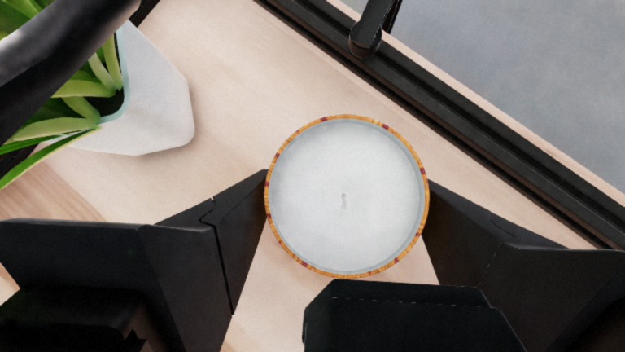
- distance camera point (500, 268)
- 6.4cm
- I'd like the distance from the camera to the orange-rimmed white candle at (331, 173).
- 9.9cm
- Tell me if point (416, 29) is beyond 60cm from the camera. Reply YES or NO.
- YES
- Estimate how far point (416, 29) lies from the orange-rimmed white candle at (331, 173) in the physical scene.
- 117.2cm
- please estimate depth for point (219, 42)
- 18.9cm
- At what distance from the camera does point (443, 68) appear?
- 100.9cm
